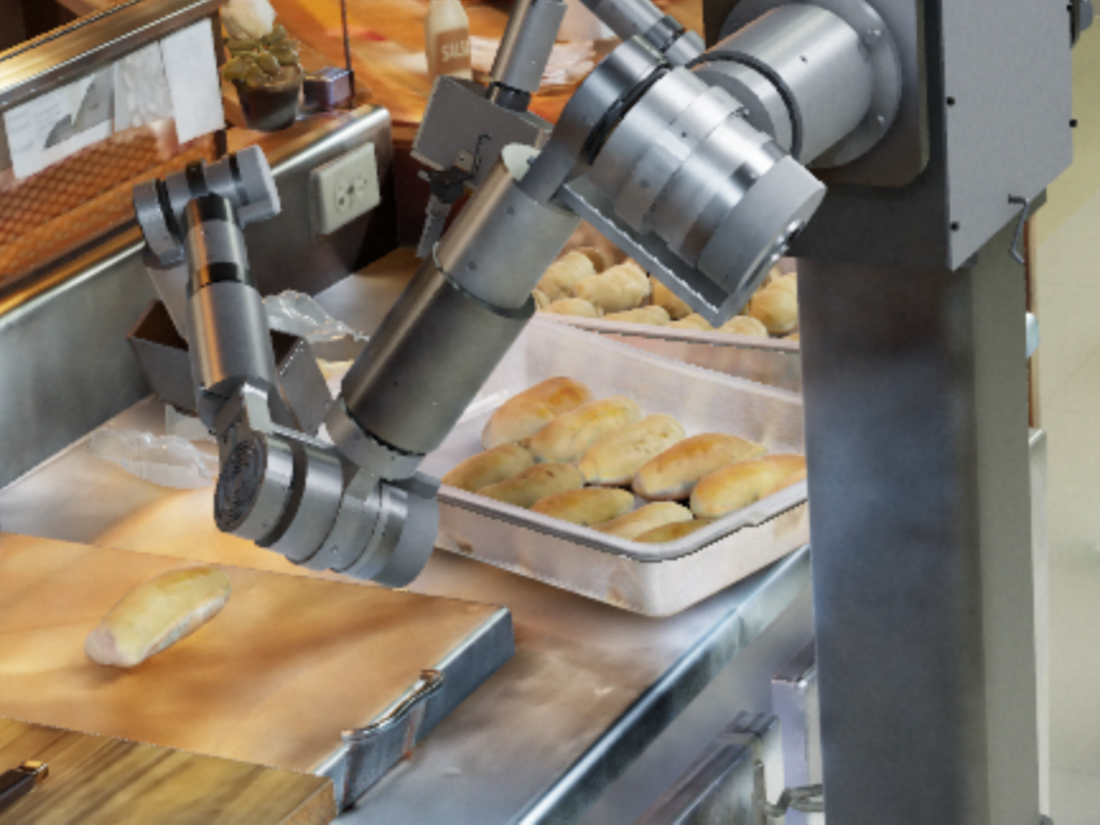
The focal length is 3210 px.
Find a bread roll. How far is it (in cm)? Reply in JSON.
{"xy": [182, 612], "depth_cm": 255.3}
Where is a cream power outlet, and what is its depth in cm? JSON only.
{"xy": [357, 187], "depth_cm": 349.8}
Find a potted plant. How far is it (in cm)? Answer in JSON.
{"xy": [248, 26], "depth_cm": 350.2}
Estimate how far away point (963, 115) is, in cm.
230.1
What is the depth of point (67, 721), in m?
2.450
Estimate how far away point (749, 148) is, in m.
2.041
